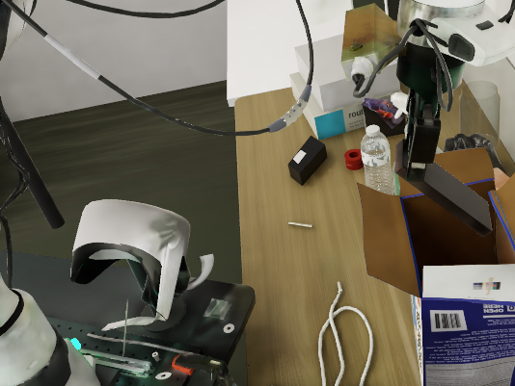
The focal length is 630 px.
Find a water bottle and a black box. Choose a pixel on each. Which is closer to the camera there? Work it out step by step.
Water bottle: pixel (376, 167), depth ≈ 136.5 cm
Black box: pixel (299, 170), depth ≈ 150.9 cm
Comparison: 136.5 < 150.9
Closer to the camera: water bottle
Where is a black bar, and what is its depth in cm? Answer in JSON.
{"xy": [467, 208], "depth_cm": 80.7}
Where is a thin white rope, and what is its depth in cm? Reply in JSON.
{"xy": [322, 330], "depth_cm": 117.2}
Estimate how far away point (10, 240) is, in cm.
86.8
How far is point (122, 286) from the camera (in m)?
1.221
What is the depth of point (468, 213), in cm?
80.0
